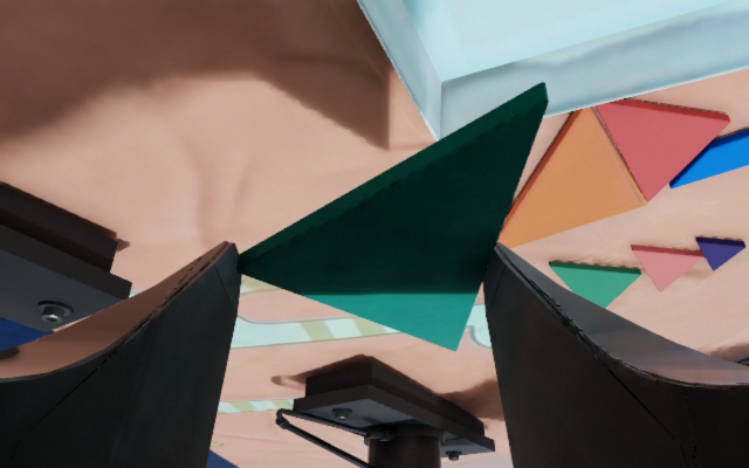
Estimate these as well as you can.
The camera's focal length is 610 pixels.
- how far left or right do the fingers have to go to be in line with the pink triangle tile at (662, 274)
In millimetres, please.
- 175 millimetres right
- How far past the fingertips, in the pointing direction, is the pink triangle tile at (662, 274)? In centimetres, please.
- about 10.9 centimetres
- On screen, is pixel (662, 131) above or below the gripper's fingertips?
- above
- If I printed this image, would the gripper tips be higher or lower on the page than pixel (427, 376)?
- higher
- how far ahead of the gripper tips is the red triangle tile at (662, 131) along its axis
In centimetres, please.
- about 9.9 centimetres
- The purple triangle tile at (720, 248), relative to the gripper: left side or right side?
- right
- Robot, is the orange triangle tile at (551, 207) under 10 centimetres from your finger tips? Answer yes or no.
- no
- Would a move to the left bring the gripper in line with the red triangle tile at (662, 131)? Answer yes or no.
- no
